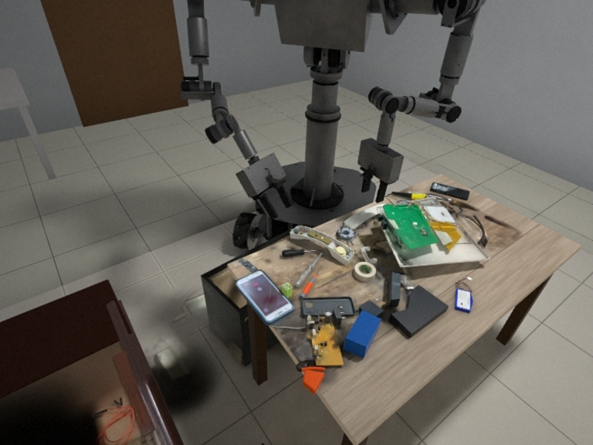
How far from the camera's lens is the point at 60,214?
2076 millimetres

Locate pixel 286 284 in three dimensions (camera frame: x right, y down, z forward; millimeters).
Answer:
(-27, 163, 973)

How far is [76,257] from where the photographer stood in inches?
71.20

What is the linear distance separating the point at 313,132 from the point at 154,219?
3.566ft

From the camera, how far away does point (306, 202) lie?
1.660 m

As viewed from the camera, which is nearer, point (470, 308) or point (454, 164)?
point (470, 308)

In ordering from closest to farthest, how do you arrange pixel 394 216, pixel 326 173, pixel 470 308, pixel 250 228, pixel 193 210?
pixel 470 308 < pixel 394 216 < pixel 326 173 < pixel 250 228 < pixel 193 210

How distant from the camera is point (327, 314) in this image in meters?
0.895

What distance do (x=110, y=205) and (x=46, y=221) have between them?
0.324m

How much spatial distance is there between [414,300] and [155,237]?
1.443m

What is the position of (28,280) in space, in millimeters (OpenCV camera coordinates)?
(-1216, 265, 1681)

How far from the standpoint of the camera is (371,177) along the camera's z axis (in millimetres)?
1146

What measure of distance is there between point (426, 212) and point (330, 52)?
65.5 cm

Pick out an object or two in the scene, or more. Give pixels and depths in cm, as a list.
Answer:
- black angular block (421, 300): 96.1 cm
- blue battery pack (463, 299): 98.1 cm
- white handset base shell (312, 235): 112.6 cm
- smartphone (268, 298): 96.1 cm
- yellow power board (329, 351): 84.7 cm
- green circuit board (422, 233): 105.4 cm

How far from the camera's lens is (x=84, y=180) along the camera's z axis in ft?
7.752

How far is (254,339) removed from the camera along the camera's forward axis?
116.1 centimetres

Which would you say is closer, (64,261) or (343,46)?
(343,46)

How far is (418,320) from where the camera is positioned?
91.1 centimetres
